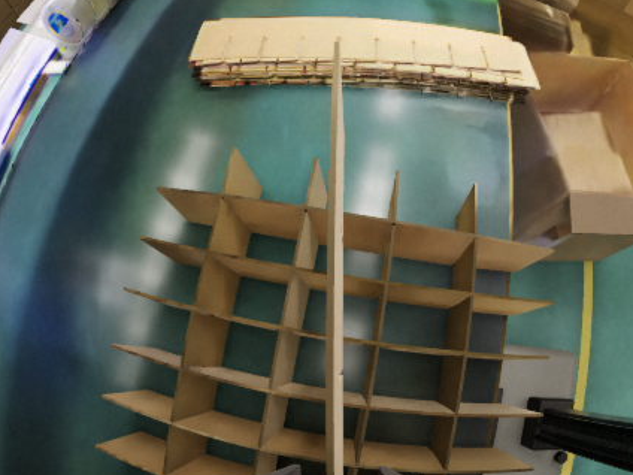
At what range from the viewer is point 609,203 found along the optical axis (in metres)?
0.67

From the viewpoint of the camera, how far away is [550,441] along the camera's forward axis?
721 mm

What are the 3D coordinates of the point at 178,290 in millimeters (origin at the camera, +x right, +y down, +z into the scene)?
(-173, 67, 437)

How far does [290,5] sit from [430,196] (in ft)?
1.47

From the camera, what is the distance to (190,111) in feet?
1.71

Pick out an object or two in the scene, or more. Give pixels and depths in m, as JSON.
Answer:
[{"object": "brown slotted strip", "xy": [333, 471], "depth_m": 0.122}, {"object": "long strip", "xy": [435, 56], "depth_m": 0.473}]

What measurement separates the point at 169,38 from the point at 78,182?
0.31 metres

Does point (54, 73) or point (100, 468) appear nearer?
point (100, 468)

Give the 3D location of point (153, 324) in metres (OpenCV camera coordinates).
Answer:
(-0.206, 0.110, 0.425)

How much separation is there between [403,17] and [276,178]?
387 millimetres

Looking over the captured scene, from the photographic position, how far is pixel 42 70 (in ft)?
1.86

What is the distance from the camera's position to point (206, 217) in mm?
431

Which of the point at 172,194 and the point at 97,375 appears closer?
the point at 172,194

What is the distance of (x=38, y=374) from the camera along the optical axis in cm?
40.9

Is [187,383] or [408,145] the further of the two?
[408,145]

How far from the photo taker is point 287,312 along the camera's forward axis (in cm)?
33.0

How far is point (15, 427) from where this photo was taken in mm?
383

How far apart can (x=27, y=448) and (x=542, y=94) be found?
156.2 centimetres
